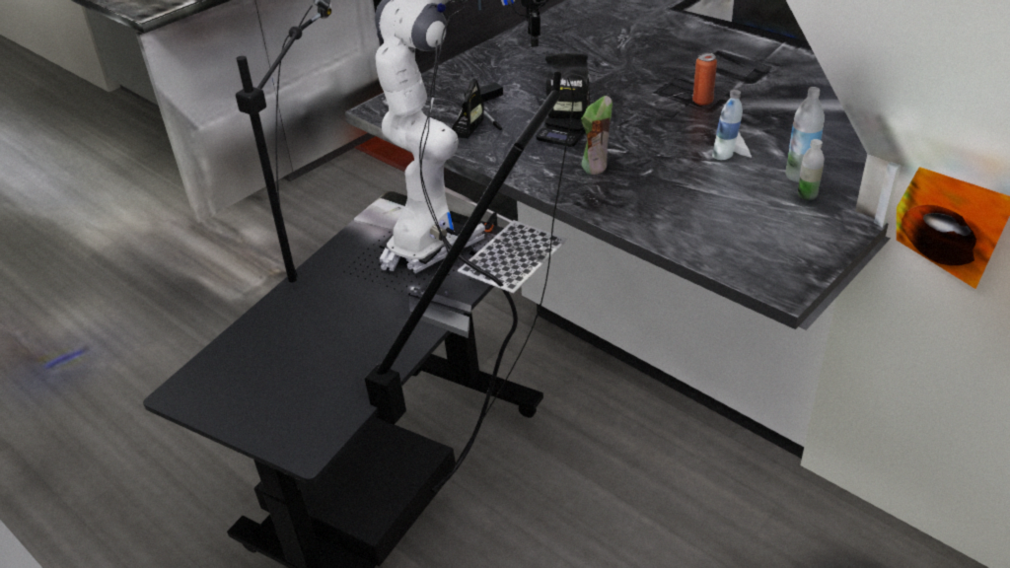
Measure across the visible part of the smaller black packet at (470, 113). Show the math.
True size ≈ 16.7 cm
Endpoints: (462, 137), (480, 89)
Size in pixels = sqrt((480 - 462)^2 + (137 - 89)^2) = 51 px
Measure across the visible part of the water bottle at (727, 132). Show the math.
True size ≈ 19.0 cm
Endpoints: (721, 159), (735, 98)
Size in pixels = sqrt((735 - 721)^2 + (159 - 98)^2) = 63 px
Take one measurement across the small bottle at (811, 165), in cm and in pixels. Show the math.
True size ≈ 17.4 cm
Endpoints: (805, 199), (817, 139)
Size in pixels = sqrt((817 - 805)^2 + (199 - 139)^2) = 61 px
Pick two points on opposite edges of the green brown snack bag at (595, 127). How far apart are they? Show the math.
True size ≈ 21.5 cm
Endpoints: (590, 174), (598, 99)
Size in pixels = sqrt((598 - 590)^2 + (174 - 99)^2) = 75 px
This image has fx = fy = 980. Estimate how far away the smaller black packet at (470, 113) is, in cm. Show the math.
Depth = focal length * true size / size in pixels = 980 * 16.7 / 51 = 320.9 cm
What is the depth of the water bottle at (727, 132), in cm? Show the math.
Depth = focal length * true size / size in pixels = 980 * 19.0 / 63 = 295.6 cm
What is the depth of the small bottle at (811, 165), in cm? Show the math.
Depth = focal length * true size / size in pixels = 980 * 17.4 / 61 = 279.5 cm
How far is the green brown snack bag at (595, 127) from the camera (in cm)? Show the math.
Depth = focal length * true size / size in pixels = 980 * 21.5 / 75 = 280.9 cm
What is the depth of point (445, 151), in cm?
270.1
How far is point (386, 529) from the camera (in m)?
2.821
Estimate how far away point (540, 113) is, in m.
2.314
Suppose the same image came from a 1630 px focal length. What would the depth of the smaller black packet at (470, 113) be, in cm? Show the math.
Depth = focal length * true size / size in pixels = 1630 * 16.7 / 51 = 533.7 cm
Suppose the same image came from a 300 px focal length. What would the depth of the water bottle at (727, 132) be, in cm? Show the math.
Depth = focal length * true size / size in pixels = 300 * 19.0 / 63 = 90.5 cm
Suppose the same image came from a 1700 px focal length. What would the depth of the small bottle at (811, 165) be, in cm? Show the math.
Depth = focal length * true size / size in pixels = 1700 * 17.4 / 61 = 484.9 cm
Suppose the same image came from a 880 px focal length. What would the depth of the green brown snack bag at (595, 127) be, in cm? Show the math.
Depth = focal length * true size / size in pixels = 880 * 21.5 / 75 = 252.3 cm
